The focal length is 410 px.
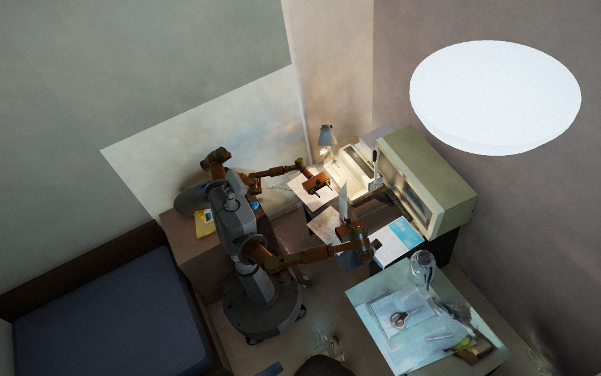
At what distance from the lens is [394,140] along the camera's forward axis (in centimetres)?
255.0

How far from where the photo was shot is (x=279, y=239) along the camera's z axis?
3467mm

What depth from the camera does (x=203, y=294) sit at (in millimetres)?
3048

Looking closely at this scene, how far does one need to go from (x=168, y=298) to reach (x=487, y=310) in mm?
2209

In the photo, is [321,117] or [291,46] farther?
[321,117]

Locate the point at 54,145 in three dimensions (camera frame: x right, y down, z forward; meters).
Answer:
(-1.328, -0.227, 2.218)

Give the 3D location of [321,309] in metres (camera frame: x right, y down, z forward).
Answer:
(0.160, 0.907, 3.054)

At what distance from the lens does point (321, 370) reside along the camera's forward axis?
95.40 inches

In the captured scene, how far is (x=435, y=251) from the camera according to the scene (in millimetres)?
2809

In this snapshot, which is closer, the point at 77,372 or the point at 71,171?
the point at 71,171

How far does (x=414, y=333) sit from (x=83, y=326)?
211.9 centimetres

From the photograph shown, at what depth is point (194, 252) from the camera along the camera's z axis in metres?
2.701

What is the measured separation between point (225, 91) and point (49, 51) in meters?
0.931

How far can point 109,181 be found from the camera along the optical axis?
8.366 feet

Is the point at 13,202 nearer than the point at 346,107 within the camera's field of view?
Yes

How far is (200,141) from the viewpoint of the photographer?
2684mm

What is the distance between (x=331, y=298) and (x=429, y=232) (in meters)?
1.060

